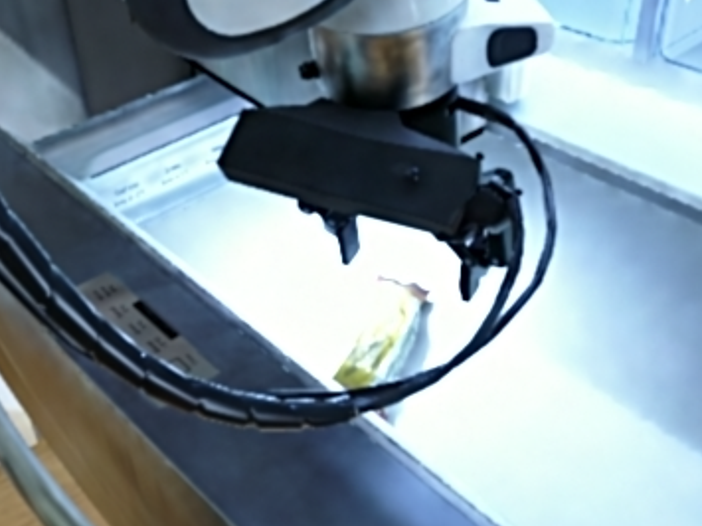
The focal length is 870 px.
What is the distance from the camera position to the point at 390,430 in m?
0.616

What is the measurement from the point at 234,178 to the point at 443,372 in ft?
0.609

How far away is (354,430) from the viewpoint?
51.2 cm

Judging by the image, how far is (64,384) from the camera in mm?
624

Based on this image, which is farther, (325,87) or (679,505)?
(679,505)

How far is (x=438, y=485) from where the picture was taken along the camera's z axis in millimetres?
491

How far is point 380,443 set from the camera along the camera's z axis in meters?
0.515

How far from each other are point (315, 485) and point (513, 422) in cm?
28.0

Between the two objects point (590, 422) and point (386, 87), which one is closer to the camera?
point (386, 87)

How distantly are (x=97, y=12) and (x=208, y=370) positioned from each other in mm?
833

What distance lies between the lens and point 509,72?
720 mm

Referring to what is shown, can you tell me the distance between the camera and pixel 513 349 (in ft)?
2.571

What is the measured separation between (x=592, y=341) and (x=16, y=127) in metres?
0.947

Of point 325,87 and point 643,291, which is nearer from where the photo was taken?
point 325,87

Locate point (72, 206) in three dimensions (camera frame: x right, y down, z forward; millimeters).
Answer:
(-231, -47, 712)

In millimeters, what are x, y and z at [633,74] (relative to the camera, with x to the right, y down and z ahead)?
(252, -169, 788)

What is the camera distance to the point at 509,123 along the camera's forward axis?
0.473 m
